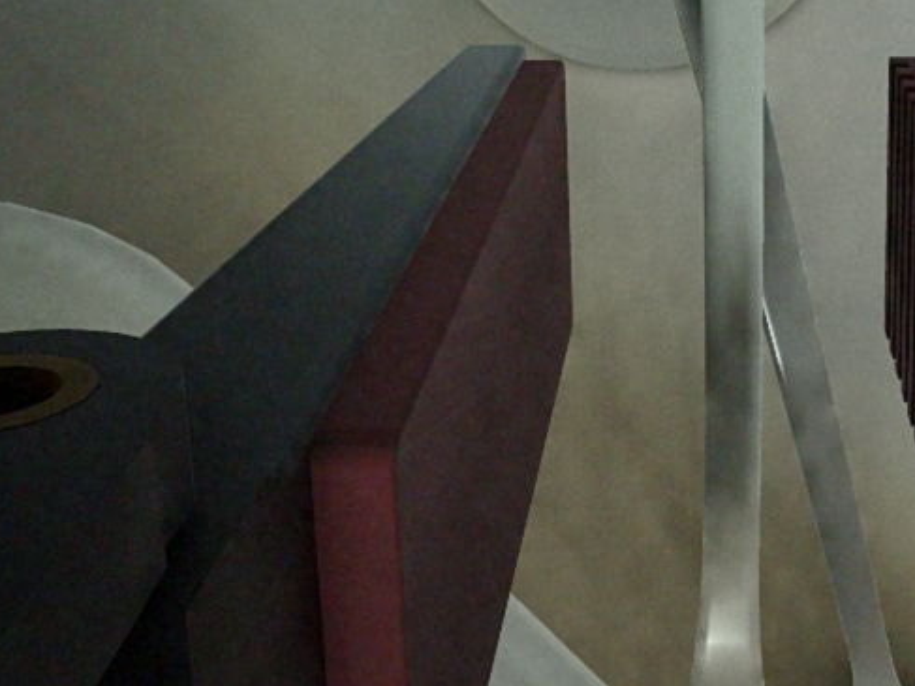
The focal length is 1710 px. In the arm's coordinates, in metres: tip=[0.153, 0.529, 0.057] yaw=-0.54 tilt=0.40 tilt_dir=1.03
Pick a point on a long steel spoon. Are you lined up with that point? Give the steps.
Long steel spoon: at (728, 25)
Where the gripper would land: (725, 249)
Gap right in the picture: about 0.001 m
Gap up in the picture: about 0.022 m
Picture right, in the arm's axes = (cos(yaw), sin(yaw)) = (cos(-0.54), sin(-0.54)) = (0.858, -0.514)
Picture up, in the arm's axes = (-sin(yaw), cos(yaw)) = (0.514, 0.858)
Move = gap right * picture right + gap up * picture up = 0.001 * (0.858, -0.514) + 0.022 * (0.514, 0.858) = (0.012, 0.018) m
Goal = tip + move = (0.153, 0.529) + (0.012, 0.018) = (0.165, 0.547) m
Distance to move = sqrt(0.012^2 + 0.018^2) = 0.022 m
Lined up (within 0.02 m)? 0.022 >= 0.02, so no
